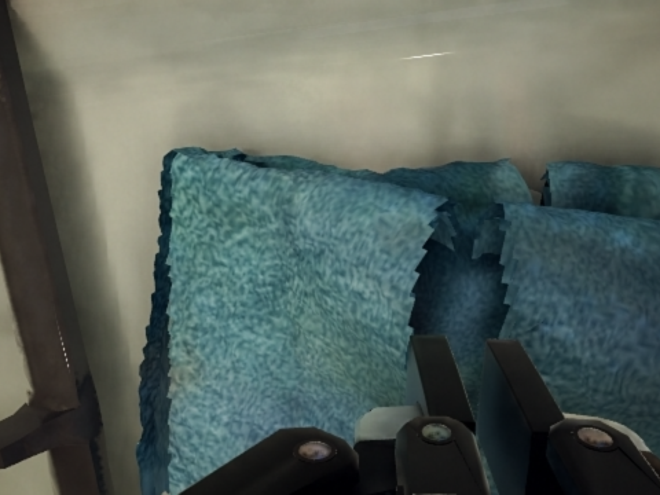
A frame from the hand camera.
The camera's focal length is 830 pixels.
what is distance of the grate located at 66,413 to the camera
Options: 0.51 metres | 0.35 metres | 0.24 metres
0.24 metres
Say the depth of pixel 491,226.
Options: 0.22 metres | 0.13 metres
0.22 metres
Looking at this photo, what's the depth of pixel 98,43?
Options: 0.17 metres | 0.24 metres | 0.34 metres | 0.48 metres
0.24 metres
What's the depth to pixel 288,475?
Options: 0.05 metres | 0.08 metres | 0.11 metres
0.11 metres
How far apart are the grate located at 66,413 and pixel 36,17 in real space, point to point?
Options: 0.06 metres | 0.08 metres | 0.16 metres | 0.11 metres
0.11 metres
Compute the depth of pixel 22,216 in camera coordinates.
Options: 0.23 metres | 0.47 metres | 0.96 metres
0.23 metres
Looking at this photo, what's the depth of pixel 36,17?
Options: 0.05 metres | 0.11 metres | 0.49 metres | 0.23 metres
0.23 metres
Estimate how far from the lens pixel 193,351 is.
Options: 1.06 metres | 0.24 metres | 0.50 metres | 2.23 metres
0.24 metres
